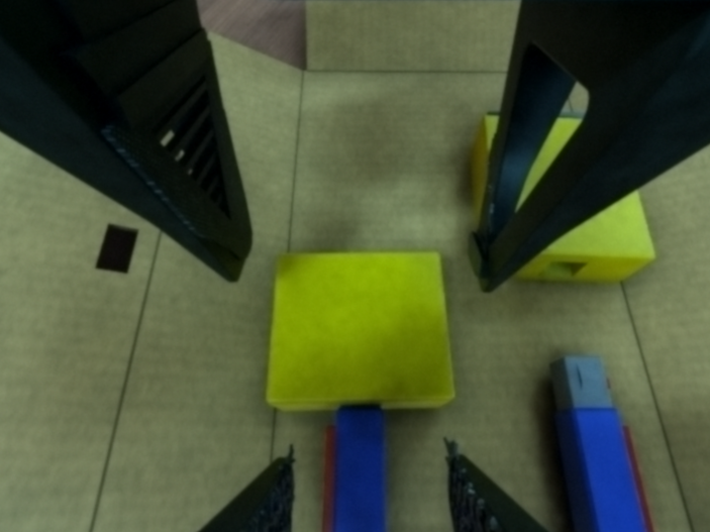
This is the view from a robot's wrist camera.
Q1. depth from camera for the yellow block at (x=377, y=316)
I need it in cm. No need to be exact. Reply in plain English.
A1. The yellow block at (x=377, y=316) has a depth from the camera of 13 centimetres.

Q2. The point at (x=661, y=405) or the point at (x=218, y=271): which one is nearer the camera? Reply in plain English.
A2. Of the point at (x=661, y=405) and the point at (x=218, y=271), the lower depth value goes to the point at (x=218, y=271).

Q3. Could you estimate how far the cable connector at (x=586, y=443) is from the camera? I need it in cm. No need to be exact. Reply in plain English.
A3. The cable connector at (x=586, y=443) sits 11 centimetres from the camera.

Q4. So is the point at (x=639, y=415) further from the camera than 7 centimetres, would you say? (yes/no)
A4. yes

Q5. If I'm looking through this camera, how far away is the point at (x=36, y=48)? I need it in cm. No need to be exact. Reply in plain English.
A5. The point at (x=36, y=48) has a depth from the camera of 5 centimetres.

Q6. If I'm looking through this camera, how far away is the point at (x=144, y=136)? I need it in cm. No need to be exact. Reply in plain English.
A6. Along the camera's viewing axis, the point at (x=144, y=136) is 7 centimetres out.

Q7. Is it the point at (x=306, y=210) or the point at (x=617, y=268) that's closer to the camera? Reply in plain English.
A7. Out of the point at (x=306, y=210) and the point at (x=617, y=268), closest to the camera is the point at (x=617, y=268).

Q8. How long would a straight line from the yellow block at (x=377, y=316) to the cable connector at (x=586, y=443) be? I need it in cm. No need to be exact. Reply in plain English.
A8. Straight-line distance, the yellow block at (x=377, y=316) to the cable connector at (x=586, y=443): 8 centimetres.

